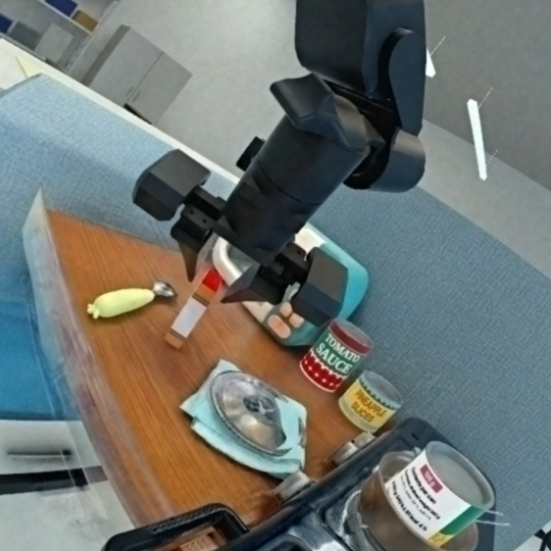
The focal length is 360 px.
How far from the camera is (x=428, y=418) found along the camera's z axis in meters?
0.47

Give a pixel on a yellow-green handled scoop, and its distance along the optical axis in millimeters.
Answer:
[116, 306], 296 millimeters

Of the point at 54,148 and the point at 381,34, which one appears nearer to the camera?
the point at 381,34

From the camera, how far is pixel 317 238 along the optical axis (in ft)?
1.58

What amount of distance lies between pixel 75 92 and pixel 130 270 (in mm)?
297

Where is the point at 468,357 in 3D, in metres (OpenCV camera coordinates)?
(0.272, 0.122, 0.450)

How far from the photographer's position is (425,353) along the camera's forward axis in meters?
0.49

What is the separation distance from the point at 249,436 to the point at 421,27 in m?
0.31

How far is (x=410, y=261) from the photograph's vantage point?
0.52 m

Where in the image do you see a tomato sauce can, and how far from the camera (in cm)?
(326,361), 44.8 cm

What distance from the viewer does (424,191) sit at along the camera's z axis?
1.722 ft

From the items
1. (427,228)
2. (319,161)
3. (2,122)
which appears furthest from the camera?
(427,228)

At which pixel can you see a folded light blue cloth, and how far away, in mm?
(291, 463), 260 mm

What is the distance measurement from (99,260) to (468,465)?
0.40 metres

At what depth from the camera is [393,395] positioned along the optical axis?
1.455 ft

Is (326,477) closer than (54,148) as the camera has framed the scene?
Yes

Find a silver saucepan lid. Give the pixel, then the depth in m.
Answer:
(251,416), 0.286 m

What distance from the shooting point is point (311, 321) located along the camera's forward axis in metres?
0.28

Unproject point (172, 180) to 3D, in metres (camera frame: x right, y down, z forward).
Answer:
(-0.077, -0.068, 0.249)

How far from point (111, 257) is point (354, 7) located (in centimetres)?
35.9

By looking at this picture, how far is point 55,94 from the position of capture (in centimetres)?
39.4
